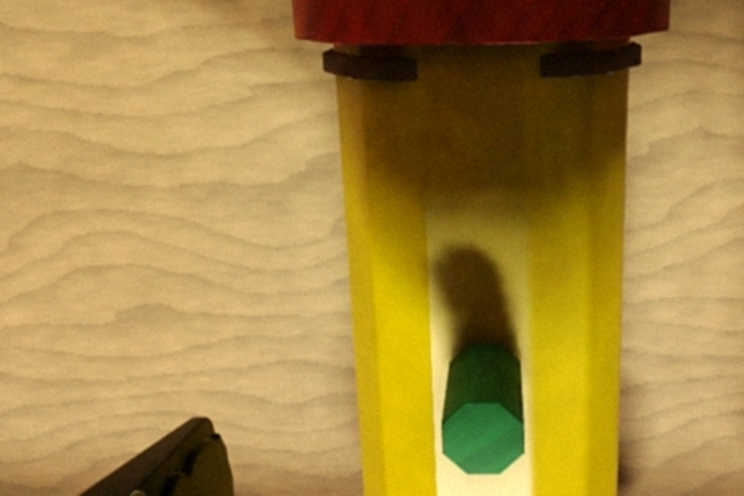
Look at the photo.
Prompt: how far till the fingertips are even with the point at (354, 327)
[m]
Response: 0.03

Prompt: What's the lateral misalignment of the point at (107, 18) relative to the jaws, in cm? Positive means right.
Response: -7

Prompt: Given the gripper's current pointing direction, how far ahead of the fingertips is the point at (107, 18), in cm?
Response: 8

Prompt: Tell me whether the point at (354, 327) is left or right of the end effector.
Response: left

